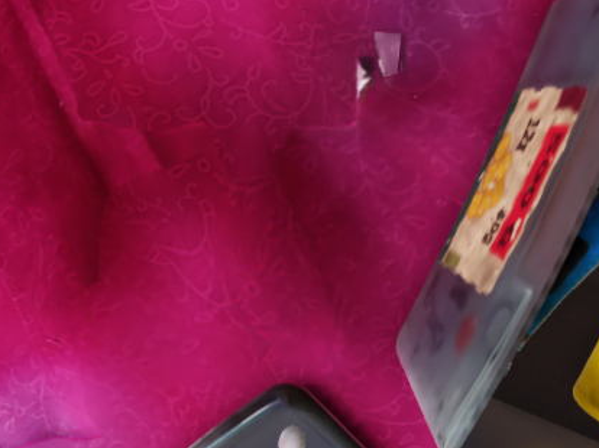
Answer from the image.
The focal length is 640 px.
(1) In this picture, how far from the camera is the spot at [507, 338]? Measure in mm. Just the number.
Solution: 139
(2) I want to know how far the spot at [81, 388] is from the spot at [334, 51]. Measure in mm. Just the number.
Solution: 141
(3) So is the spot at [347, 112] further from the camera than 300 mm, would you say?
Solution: No
